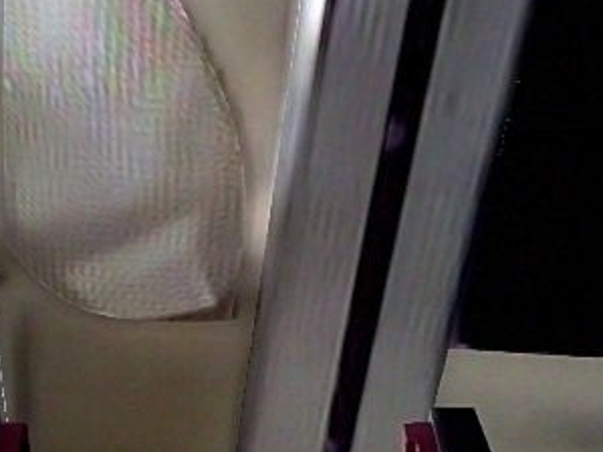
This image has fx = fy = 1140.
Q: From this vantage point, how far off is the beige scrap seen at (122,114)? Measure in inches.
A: 15.5 inches
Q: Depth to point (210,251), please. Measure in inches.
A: 17.1 inches
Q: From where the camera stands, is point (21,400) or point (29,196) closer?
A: Point (29,196)
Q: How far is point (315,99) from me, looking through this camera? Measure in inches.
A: 15.6 inches
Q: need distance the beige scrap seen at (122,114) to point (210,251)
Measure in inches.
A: 2.7 inches
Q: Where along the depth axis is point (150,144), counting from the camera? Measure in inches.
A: 15.8 inches
